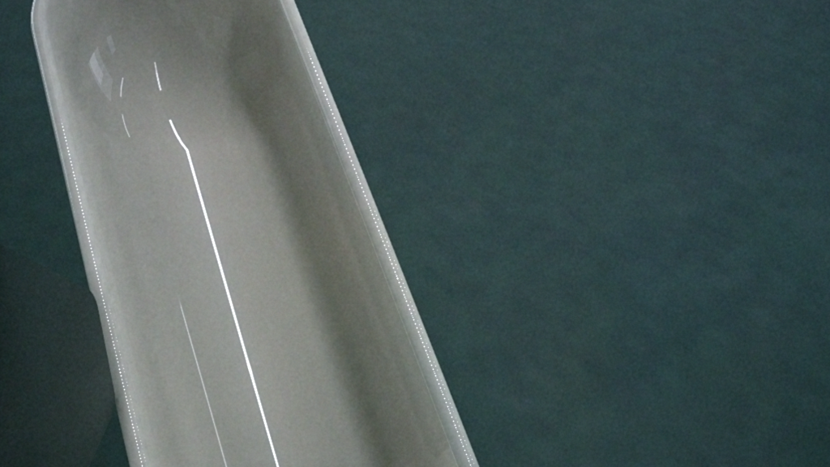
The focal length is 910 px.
Q1. Am I, at my fingertips, closer than 7 cm to point (672,339)? Return a boolean.
A1. False

Q2. Should the hand be moved left or right to match up with point (178,190)?
A2. Left

Q3. How far apart are the fingertips and point (432,142)? [centimetres]
A3. 15.9 cm

Q4. How far off is point (178,190) from whoever took this picture? [centimetres]
A4. 11.4 cm

